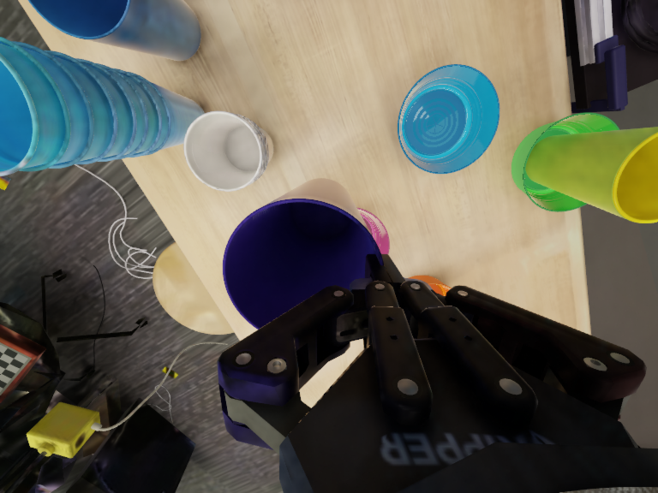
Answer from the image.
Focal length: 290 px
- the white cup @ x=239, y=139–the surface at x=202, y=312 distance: 683 millimetres
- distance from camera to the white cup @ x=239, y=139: 367 millimetres
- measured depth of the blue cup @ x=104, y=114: 205 millimetres
